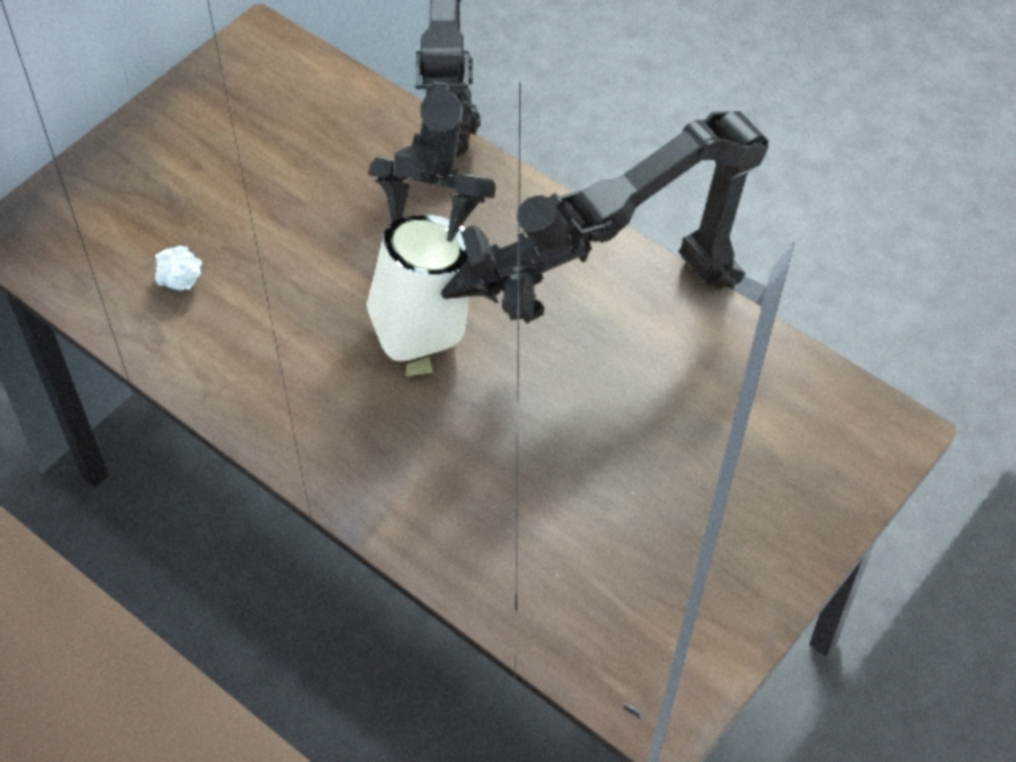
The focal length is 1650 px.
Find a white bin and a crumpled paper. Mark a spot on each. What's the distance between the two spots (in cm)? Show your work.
White bin: at (437, 323), depth ≈ 244.9 cm
Crumpled paper: at (173, 261), depth ≈ 257.1 cm
Difference across the image ≈ 42.8 cm
Depth difference = 257.1 − 244.9 = 12.2 cm
Straight-line distance = √(difference across the image² + depth difference²) = √(42.8² + 12.2²) = 44.5 cm
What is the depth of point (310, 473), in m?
2.430
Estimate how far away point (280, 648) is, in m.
3.079
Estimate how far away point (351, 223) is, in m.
2.701
